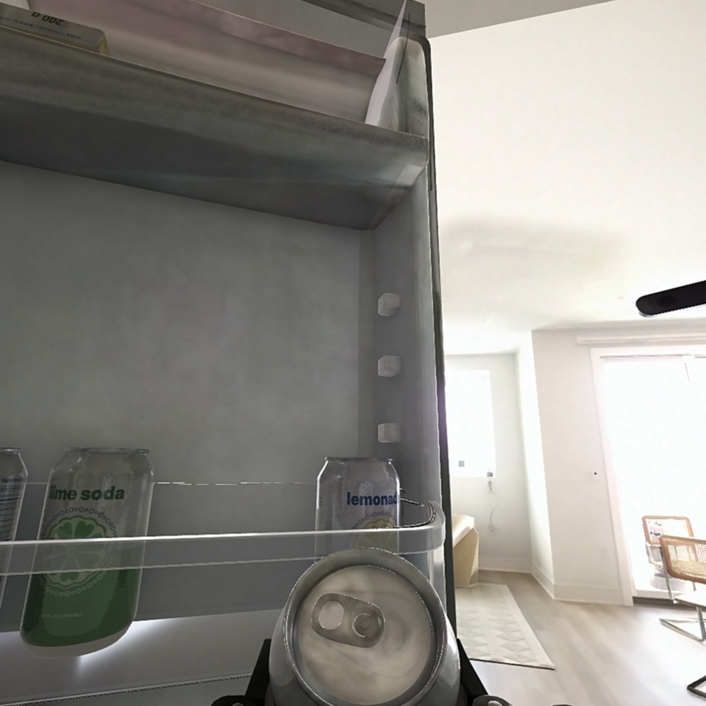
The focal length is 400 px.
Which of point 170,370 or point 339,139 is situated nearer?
point 339,139

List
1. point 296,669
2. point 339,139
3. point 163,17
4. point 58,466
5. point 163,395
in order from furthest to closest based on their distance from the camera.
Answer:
point 163,17 → point 163,395 → point 339,139 → point 58,466 → point 296,669

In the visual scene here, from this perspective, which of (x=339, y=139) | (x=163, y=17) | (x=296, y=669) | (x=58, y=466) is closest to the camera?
(x=296, y=669)

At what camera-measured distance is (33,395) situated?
1.065ft

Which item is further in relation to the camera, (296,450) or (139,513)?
(296,450)

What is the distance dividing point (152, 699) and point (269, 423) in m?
0.223

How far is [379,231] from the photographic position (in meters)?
0.447

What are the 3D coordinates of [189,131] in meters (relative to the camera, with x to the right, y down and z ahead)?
(-0.131, -0.177, 0.325)

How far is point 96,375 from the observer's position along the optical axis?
342mm

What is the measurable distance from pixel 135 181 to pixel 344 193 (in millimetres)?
198

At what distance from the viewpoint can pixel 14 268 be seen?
343mm

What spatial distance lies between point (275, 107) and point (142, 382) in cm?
25.2

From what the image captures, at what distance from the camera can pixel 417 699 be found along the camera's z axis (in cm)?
11.3

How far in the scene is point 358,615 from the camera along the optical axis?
13.8cm

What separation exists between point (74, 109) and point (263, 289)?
0.197m

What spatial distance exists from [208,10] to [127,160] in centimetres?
16.7

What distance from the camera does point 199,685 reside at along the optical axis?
0.311 m

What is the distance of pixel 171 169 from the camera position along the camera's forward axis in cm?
36.7

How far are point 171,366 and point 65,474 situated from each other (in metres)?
0.124

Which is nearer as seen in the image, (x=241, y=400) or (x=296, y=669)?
(x=296, y=669)

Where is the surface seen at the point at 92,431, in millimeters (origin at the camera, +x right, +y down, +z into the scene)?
(-216, 65, 331)

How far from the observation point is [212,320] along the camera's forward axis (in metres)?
0.383

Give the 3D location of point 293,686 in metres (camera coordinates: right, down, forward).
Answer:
(-0.018, 0.101, 0.121)
